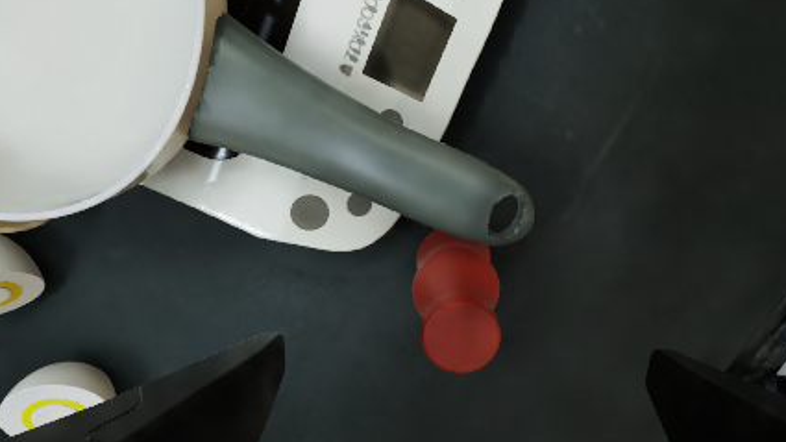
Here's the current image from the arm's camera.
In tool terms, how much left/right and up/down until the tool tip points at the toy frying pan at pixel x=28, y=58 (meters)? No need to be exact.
0.13 m left / 0.07 m up.
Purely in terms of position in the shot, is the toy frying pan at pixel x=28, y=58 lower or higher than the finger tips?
Higher.
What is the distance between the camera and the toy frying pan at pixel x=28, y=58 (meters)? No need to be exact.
0.14 m.
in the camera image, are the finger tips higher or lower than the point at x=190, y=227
Lower.
